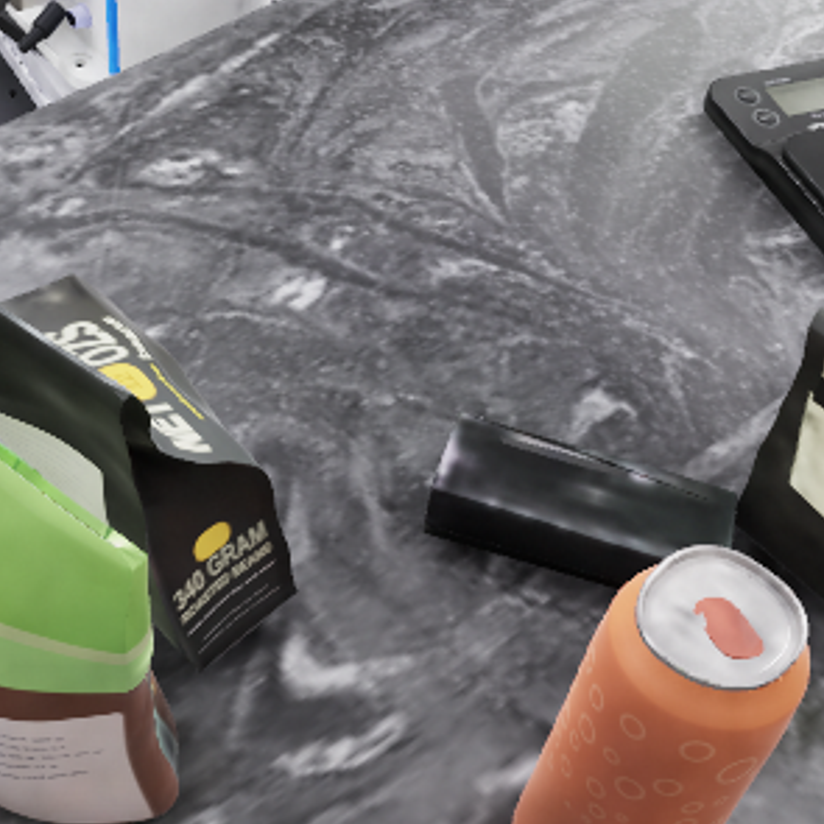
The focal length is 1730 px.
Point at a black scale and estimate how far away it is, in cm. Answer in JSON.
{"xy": [814, 124], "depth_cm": 93.1}
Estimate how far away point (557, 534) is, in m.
0.720
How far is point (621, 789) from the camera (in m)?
0.562
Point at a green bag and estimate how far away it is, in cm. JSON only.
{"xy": [40, 568], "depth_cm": 50.0}
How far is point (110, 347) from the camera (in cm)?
62.3
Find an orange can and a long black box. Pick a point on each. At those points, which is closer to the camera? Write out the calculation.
Orange can: at (666, 657), depth: about 52.0 cm
Long black box: at (534, 493), depth: about 72.5 cm
Compare the depths: 52.0 < 72.5
Closer: orange can
